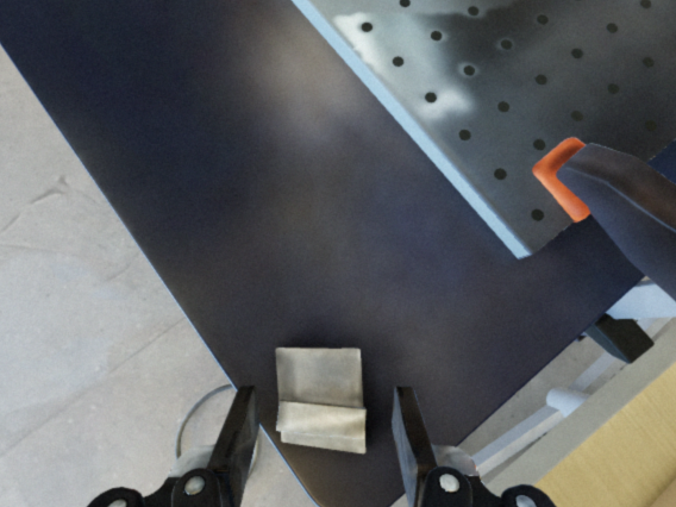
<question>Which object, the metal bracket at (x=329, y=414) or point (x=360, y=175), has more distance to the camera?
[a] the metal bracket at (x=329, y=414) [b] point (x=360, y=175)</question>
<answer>[b]</answer>
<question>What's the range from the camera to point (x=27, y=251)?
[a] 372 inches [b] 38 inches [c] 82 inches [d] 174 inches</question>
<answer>[b]</answer>
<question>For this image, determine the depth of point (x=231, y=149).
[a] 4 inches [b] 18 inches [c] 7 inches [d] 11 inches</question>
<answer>[c]</answer>
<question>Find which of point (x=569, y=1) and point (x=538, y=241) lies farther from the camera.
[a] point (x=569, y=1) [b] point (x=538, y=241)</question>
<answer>[a]</answer>
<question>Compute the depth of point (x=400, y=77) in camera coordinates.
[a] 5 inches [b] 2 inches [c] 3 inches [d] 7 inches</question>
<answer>[d]</answer>
